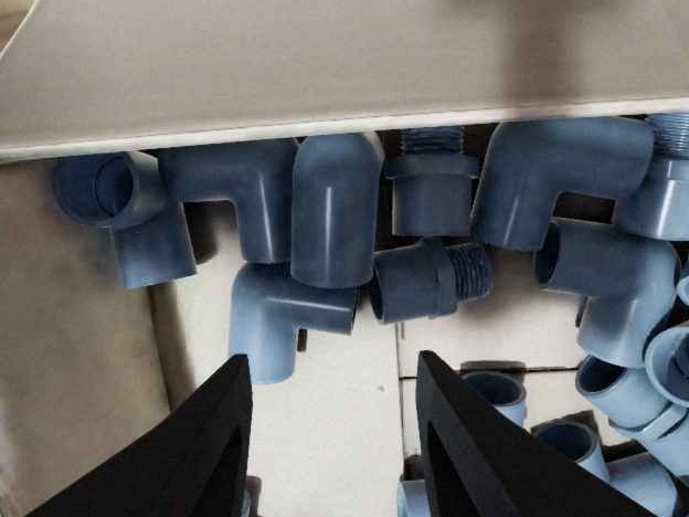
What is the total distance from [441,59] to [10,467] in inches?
5.83

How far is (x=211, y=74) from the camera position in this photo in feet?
0.395

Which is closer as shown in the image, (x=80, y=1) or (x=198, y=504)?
(x=198, y=504)

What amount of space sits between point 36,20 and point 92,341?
9.9 cm

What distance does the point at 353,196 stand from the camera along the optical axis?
0.147 metres

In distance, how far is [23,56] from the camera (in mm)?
137

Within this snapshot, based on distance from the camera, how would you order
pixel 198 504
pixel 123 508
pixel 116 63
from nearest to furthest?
pixel 123 508 → pixel 198 504 → pixel 116 63

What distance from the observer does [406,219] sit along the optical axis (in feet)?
0.555

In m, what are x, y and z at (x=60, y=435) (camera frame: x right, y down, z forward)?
(-0.085, 0.053, 0.158)

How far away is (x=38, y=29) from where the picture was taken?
14.5 centimetres

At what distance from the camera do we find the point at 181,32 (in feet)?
0.444

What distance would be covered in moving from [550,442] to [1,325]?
20.4 cm

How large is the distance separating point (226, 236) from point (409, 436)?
0.116m

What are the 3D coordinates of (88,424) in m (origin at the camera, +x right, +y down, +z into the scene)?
(-0.084, 0.054, 0.172)

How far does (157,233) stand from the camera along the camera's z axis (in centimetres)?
17.7

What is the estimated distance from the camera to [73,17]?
0.146m

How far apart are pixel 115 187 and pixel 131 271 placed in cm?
3.3

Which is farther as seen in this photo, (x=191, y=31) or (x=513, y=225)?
(x=513, y=225)

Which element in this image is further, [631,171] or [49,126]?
[631,171]

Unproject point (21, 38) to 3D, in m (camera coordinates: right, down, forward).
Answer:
(-0.088, -0.060, 0.143)

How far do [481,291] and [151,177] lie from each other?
116mm

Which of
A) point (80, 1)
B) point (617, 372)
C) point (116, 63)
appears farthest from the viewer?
point (617, 372)

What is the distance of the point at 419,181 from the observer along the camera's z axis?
0.166 metres
